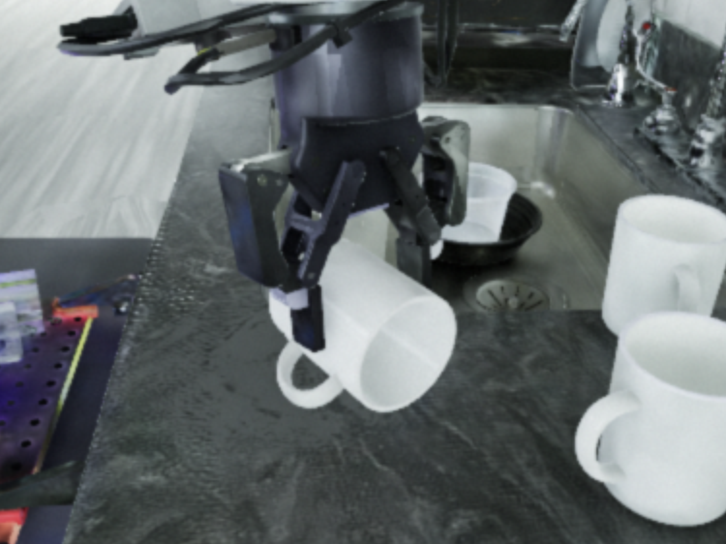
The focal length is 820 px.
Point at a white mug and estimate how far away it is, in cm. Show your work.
Location: (380, 364)
Edges: (306, 408), (397, 269)
Apparent size = √((397 − 306)² + (408 − 269)²) = 166 px
Real size ≈ 8.7 cm
Depth = focal length × real size ÷ apparent size = 820 × 8.7 ÷ 166 = 43.0 cm
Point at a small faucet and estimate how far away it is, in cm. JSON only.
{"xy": [622, 76], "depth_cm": 106.2}
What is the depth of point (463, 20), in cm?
111.6
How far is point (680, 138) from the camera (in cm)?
93.8
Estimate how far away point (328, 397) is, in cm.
42.9
